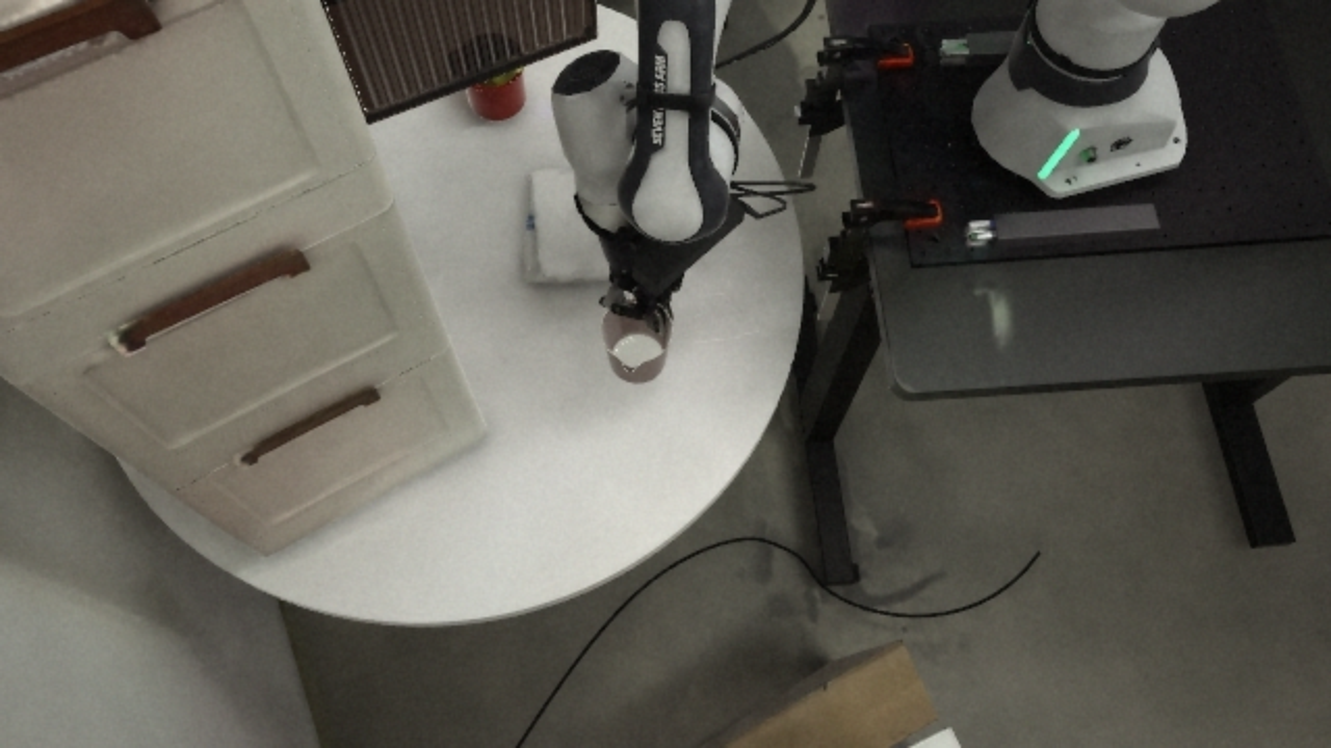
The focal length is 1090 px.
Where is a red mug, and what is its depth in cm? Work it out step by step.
Pixel: (504, 107)
Edges: (472, 108), (526, 91)
Apparent size = sqrt((526 - 472)**2 + (108 - 91)**2) = 57 px
Physical size ~ 7.5 cm
Distance = focal length * physical size / apparent size = 1090 * 7.5 / 57 = 143.4 cm
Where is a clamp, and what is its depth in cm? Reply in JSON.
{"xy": [839, 277], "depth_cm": 124.2}
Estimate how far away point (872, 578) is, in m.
2.005
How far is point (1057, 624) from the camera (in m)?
1.979
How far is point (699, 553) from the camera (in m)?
2.013
